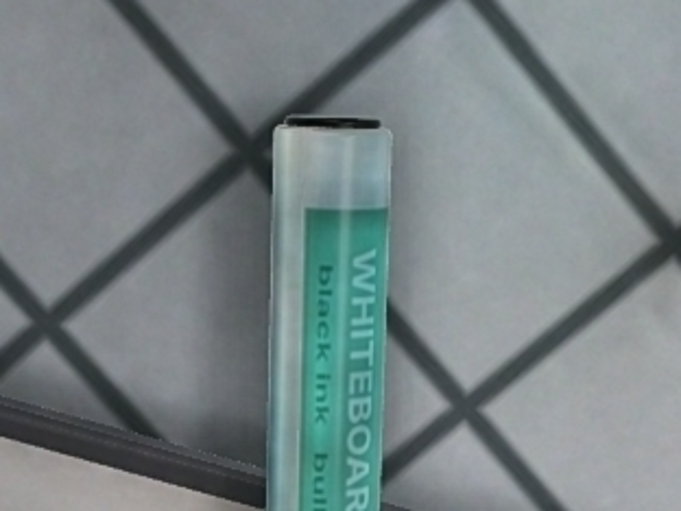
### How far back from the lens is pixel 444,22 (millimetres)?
198 mm

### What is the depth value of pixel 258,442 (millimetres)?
206 mm

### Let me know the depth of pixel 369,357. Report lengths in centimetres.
18.3 cm

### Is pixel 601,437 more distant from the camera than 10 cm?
yes

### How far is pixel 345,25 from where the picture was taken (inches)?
7.8 in

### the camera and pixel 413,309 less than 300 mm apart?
yes

